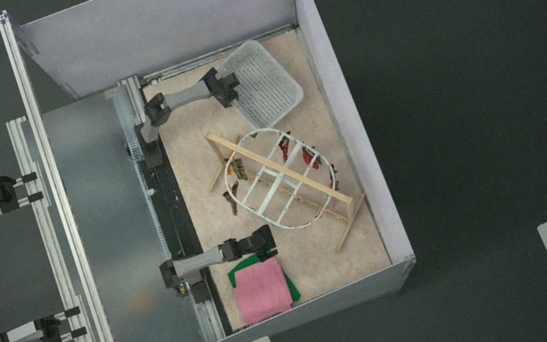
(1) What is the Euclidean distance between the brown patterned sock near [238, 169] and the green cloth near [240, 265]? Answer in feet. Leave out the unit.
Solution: 1.5
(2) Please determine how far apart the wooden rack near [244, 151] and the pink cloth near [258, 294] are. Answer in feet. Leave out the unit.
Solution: 2.5
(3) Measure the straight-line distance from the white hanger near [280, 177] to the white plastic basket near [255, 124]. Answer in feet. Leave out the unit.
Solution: 1.8
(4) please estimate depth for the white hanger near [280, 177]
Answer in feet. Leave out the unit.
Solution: 13.5
